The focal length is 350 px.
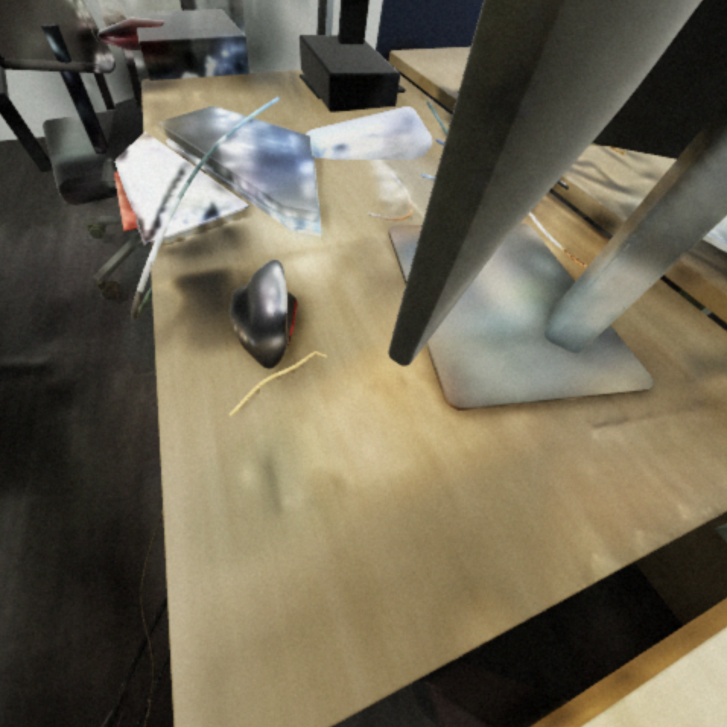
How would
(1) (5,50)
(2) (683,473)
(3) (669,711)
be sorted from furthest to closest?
(1) (5,50) → (2) (683,473) → (3) (669,711)

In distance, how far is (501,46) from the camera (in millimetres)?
65

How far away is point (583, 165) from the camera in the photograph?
564mm

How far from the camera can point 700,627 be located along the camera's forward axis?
0.165 meters

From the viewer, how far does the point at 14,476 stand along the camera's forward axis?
842mm

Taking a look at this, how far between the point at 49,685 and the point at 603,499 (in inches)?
40.71

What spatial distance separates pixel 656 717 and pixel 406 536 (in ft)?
0.499

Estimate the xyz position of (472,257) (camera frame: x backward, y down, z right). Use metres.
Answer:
(-0.125, -0.042, 0.036)

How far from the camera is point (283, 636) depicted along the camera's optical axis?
0.782ft

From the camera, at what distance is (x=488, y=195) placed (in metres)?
0.095

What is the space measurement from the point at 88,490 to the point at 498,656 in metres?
1.023

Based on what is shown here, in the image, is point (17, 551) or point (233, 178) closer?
point (233, 178)

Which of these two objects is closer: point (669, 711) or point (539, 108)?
point (539, 108)

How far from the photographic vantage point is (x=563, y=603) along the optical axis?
0.981 metres

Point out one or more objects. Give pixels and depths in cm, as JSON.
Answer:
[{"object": "computer mouse", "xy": [256, 332], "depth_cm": 30.1}]

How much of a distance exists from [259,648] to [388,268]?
0.357 meters

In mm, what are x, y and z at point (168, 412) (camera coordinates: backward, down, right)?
(-285, 33, -174)

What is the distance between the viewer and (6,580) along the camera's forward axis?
2.489 feet
